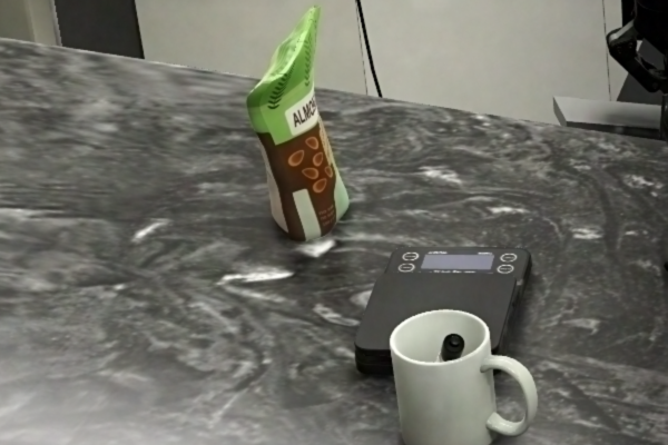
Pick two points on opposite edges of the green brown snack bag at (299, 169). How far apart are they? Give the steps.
Real span ≈ 19.3 cm
Edges: (281, 43), (310, 240)
Span in pixels = √((310 − 281)² + (240 − 43)²) = 199 px
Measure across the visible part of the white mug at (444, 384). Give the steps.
Real span ≈ 11.1 cm
Edges: (396, 391), (529, 373)
Span in pixels = √((529 − 396)² + (391 − 373)²) = 134 px
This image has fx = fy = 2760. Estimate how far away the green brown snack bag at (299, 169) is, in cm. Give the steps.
Distance = focal length × real span ÷ span in pixels = 2760 × 19.3 ÷ 199 = 267.7 cm
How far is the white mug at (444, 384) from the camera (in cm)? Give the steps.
Distance = focal length × real span ÷ span in pixels = 2760 × 11.1 ÷ 134 = 228.6 cm
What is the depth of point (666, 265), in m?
2.450
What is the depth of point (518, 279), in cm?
245.4
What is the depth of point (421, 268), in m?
2.492
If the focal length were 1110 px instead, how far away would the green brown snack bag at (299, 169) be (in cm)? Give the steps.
Distance = focal length × real span ÷ span in pixels = 1110 × 19.3 ÷ 199 = 107.7 cm
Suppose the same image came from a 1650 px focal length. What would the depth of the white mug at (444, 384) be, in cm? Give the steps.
Distance = focal length × real span ÷ span in pixels = 1650 × 11.1 ÷ 134 = 136.7 cm
